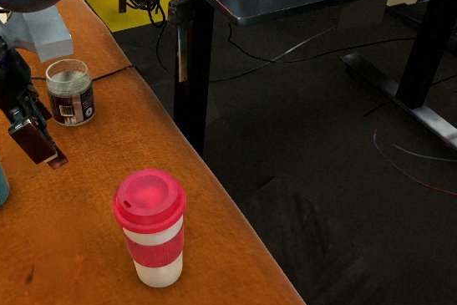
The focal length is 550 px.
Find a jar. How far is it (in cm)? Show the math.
Location: (78, 82)
Edge pixels: (65, 59), (74, 126)
Size in the image = √((74 − 65)² + (126 − 59)²) = 68 px
Real size ≈ 13.0 cm
Distance from the camera = focal length × real size / size in the image = 550 × 13.0 / 68 = 105.1 cm
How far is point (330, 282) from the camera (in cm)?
133.9
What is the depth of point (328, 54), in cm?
212.9
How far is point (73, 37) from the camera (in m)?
1.341
